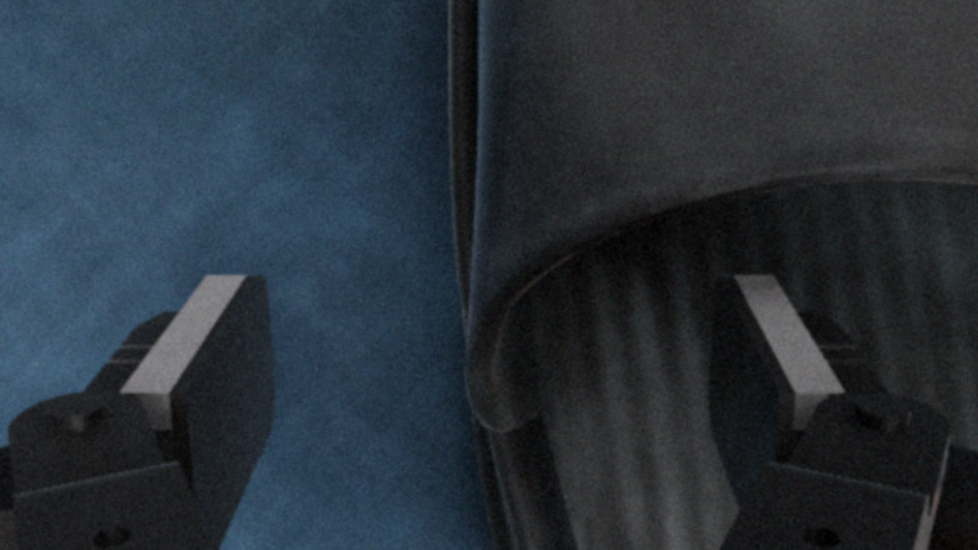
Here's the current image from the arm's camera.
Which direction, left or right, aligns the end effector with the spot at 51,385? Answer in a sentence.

Compared with the jaws, the spot at 51,385 is off to the left.

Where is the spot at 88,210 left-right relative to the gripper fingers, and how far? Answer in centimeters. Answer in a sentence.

The arm's lateral step to align the jaws with the spot at 88,210 is 6.7 centimeters to the left.

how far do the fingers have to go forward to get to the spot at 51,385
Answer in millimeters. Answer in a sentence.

Only counting the approach direction, the spot at 51,385 is forward of the fingertip plane by 35 millimeters.

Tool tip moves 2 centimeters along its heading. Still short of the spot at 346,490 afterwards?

yes

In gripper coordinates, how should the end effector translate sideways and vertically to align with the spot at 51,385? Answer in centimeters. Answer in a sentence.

In the gripper's own frame, pointing the fingers straight at the spot at 51,385 calls for a shift of 7.2 centimeters to the left and 2.2 centimeters down.

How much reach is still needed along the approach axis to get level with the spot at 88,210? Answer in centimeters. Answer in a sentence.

Along where the gripper points, the separation between its tips and the spot at 88,210 is 4.5 centimeters.

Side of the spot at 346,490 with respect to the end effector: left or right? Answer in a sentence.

Horizontally, the spot at 346,490 is offset from the gripper to the left.

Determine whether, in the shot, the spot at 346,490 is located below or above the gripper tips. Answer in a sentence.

In the shot, the spot at 346,490 is below the gripper tips.

